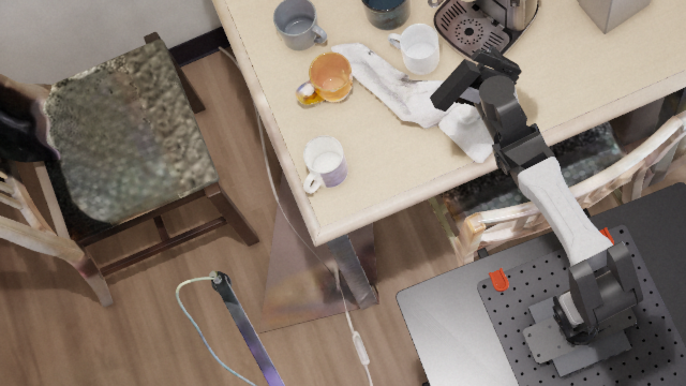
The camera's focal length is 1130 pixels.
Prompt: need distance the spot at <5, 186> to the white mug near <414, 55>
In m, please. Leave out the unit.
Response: 0.97

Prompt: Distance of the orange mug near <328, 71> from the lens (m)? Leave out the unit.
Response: 2.30

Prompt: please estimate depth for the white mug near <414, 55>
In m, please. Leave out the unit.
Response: 2.31

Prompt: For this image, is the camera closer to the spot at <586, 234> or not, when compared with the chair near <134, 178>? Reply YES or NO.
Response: YES

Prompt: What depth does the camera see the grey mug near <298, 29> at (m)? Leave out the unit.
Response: 2.36

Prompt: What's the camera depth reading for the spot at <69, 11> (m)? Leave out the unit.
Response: 2.80

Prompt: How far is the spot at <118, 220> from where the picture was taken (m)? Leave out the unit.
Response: 2.61

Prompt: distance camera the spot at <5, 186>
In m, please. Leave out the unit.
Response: 2.54

